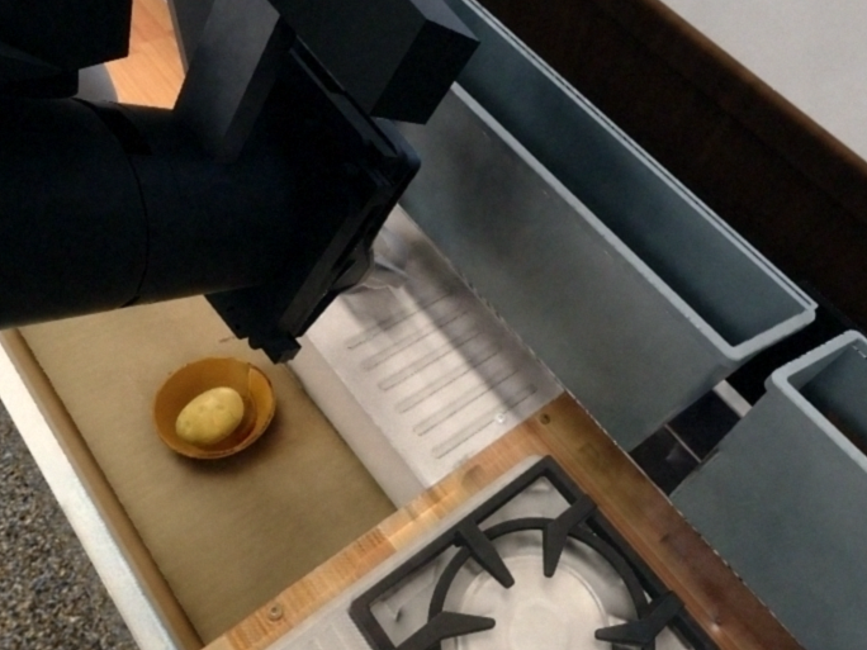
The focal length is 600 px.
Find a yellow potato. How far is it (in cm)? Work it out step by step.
Pixel: (219, 414)
Opposite edges: (180, 437), (240, 397)
Size in the image = sqrt((240 - 180)^2 + (437 - 397)^2) = 72 px
Real size ≈ 4.7 cm
Depth = focal length * real size / size in the image = 600 * 4.7 / 72 = 39.2 cm
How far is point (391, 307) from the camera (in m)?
0.395
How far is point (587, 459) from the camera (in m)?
0.367
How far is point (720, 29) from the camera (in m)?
0.201
